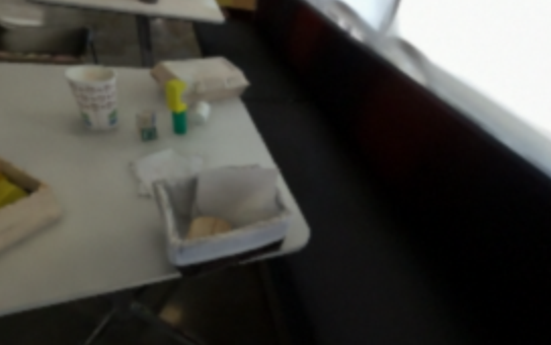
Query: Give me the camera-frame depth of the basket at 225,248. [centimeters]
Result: 46.2 centimetres
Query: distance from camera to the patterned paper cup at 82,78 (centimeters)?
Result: 75.0 centimetres
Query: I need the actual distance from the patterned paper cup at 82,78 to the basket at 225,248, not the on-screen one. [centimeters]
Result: 53.2 centimetres
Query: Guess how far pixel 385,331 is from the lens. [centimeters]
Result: 71.3 centimetres
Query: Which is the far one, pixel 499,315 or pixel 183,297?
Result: Pixel 183,297
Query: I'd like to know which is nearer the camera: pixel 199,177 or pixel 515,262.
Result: Pixel 199,177
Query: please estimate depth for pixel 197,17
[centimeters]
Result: 158.0 centimetres
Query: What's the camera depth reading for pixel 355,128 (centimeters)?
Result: 130.9 centimetres
